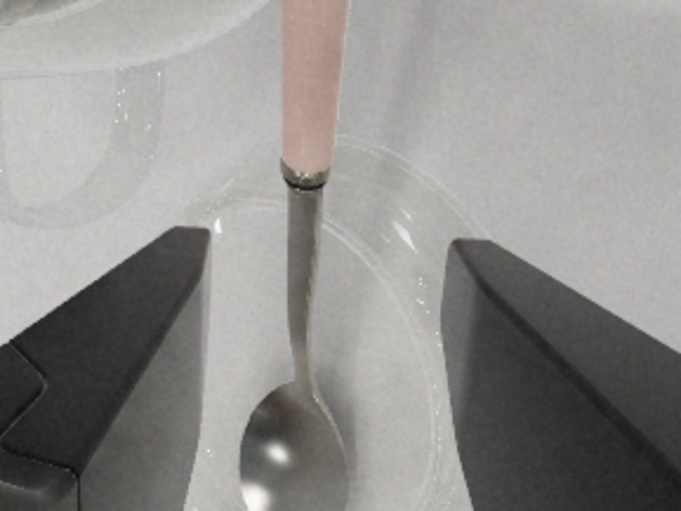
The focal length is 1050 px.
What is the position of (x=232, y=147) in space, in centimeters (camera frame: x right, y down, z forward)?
(-2.3, -2.3, 22.3)

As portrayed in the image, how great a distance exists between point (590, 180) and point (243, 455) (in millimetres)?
97

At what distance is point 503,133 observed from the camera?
0.186 meters

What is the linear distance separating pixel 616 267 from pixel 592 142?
2.1 centimetres

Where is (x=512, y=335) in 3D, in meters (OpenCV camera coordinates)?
(0.014, 0.006, 0.087)

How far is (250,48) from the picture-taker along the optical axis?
0.215 metres

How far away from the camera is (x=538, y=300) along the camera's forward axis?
0.091 metres

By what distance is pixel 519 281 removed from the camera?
9.5 cm

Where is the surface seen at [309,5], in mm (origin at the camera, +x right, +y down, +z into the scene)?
(-4, -36, 148)

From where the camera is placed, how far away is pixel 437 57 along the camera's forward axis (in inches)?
7.50

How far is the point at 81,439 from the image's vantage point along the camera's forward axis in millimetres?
62

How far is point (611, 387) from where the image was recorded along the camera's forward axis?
0.074 metres

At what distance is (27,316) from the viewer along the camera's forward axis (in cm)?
27.6

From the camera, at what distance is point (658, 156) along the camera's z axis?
0.562 feet
